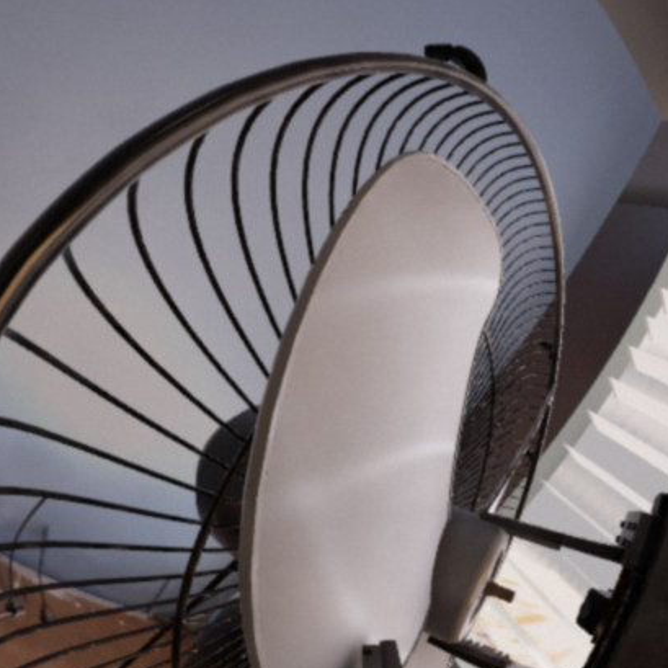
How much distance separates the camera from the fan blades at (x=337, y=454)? Somewhere near 5.5 centimetres.
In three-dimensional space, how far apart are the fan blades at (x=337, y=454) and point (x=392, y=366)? Best guess: 2.7 centimetres.
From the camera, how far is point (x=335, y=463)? Roughly 5.5 centimetres from the viewpoint.
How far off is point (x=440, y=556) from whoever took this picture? About 14.8 centimetres.
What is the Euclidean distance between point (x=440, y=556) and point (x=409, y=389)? roughly 10.8 centimetres
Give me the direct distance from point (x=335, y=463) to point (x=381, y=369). It comes to 2.2 centimetres.
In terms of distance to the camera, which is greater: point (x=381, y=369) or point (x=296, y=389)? Point (x=381, y=369) is more distant.
